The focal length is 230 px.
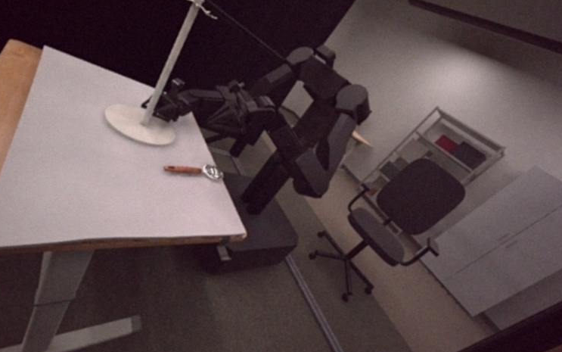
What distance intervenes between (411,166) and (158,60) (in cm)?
214.2

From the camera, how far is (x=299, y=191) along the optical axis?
33.48 inches

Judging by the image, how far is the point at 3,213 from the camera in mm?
380

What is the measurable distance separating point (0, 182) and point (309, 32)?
194.3cm

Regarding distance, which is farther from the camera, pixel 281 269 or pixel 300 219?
pixel 300 219

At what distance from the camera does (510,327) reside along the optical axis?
913 mm

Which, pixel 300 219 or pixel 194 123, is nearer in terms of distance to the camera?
pixel 194 123

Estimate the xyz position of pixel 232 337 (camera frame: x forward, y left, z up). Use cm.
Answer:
(105.0, 21.6, -72.5)

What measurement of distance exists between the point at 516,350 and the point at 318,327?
34.15 inches

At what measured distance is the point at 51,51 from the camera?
2.593ft

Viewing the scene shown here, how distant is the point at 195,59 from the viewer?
6.204 feet

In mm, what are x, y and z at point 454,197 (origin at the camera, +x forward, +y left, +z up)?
(1762, -1312, -165)

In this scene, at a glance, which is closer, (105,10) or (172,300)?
(172,300)

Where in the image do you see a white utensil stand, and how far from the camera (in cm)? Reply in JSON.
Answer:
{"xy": [161, 134], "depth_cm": 79.6}

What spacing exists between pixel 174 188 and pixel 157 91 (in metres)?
0.315

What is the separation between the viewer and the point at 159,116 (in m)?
0.774

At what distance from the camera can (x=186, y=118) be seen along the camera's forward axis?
101.8cm

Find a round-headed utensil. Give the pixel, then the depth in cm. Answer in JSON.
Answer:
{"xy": [190, 170], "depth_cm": 73.1}

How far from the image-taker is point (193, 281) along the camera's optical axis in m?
1.132
